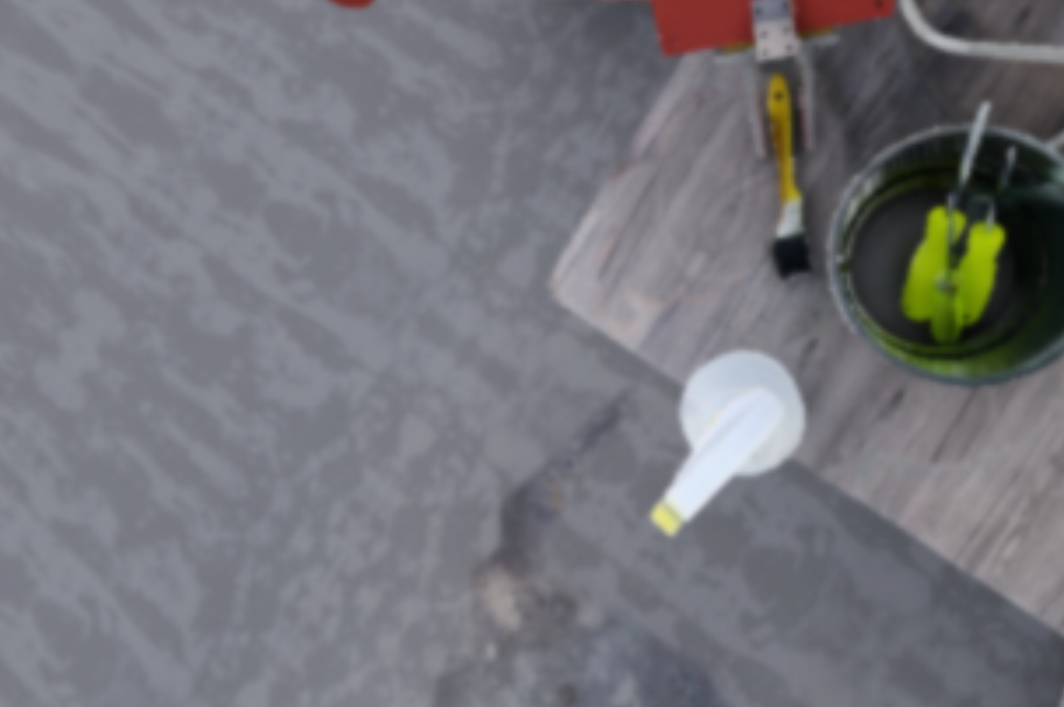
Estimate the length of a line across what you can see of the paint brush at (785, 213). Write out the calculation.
True span ≈ 14.8 cm
Edge pixels: (770, 103), (794, 275)
Apparent span = √((794 - 770)² + (275 - 103)²) = 174 px
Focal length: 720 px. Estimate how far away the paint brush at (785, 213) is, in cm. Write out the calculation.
Distance = focal length × true span / apparent span = 720 × 14.8 / 174 = 61.2 cm
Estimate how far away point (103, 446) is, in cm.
160.8
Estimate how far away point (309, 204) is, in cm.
152.7
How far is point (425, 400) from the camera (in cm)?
143.2
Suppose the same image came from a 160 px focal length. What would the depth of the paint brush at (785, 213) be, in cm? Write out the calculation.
Distance = focal length × true span / apparent span = 160 × 14.8 / 174 = 13.6 cm
